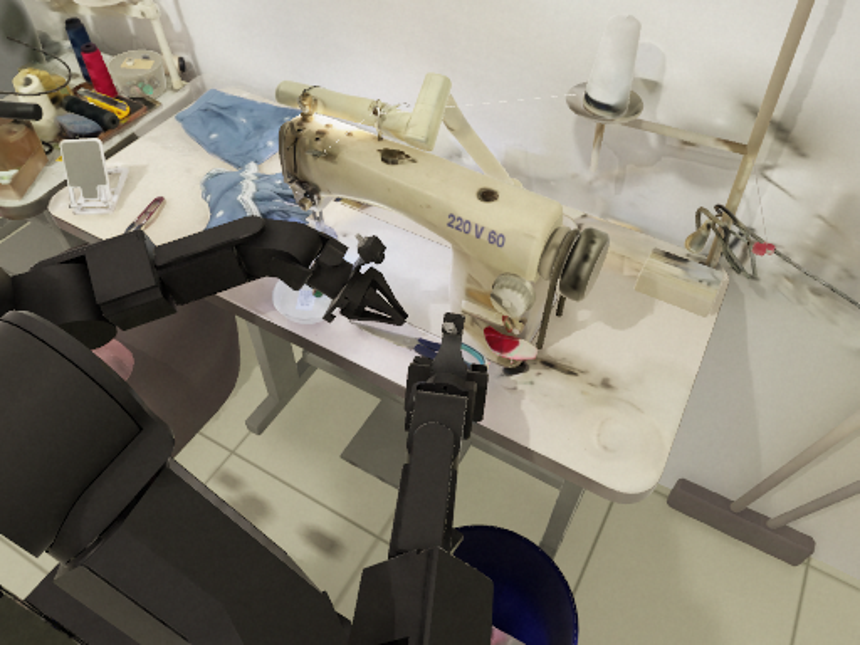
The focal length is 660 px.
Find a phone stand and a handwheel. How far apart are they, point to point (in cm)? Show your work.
Phone stand: at (91, 180), depth ≈ 112.7 cm
Handwheel: at (593, 256), depth ≈ 80.9 cm
Gap in the image plane ≈ 80.1 cm
Depth gap = 112.7 − 80.9 = 31.8 cm
Total distance = √(gap in the image plane² + depth gap²) = √(80.1² + 31.8²) = 86.2 cm
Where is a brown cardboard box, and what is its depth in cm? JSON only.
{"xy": [14, 192], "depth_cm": 116.6}
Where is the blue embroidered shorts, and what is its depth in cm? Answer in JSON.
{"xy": [256, 136], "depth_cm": 126.6}
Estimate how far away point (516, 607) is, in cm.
138.5
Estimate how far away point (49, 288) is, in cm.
83.0
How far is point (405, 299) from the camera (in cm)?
102.9
